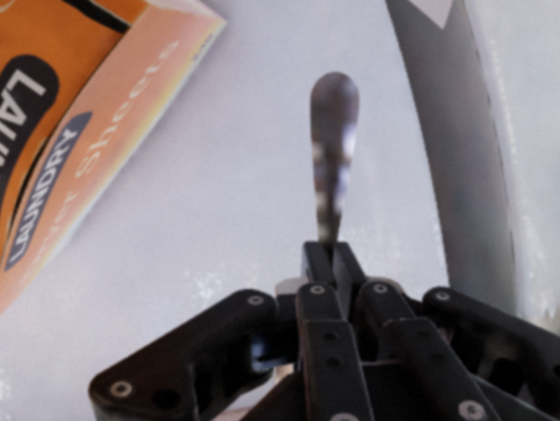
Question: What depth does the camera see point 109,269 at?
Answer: approximately 28.2 cm

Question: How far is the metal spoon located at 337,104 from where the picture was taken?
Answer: approximately 14.9 cm

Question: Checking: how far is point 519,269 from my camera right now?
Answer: approximately 30.3 cm

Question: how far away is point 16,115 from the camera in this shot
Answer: approximately 11.7 cm

